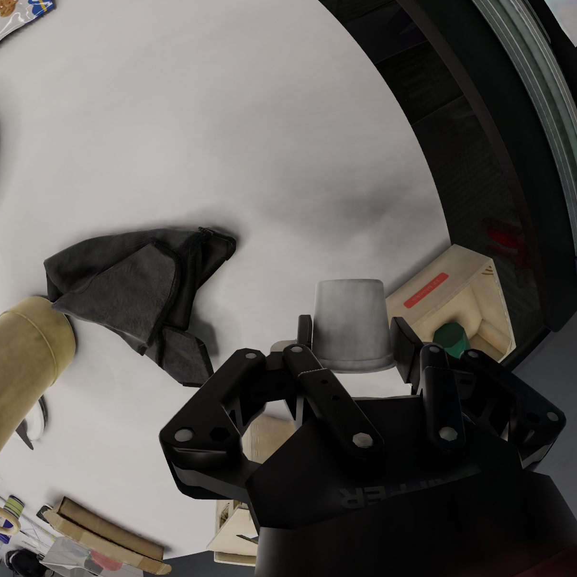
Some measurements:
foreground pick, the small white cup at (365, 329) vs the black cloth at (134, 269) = the small white cup
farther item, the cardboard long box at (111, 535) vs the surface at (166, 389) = the cardboard long box at (111, 535)
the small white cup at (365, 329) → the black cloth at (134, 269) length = 7.3 in
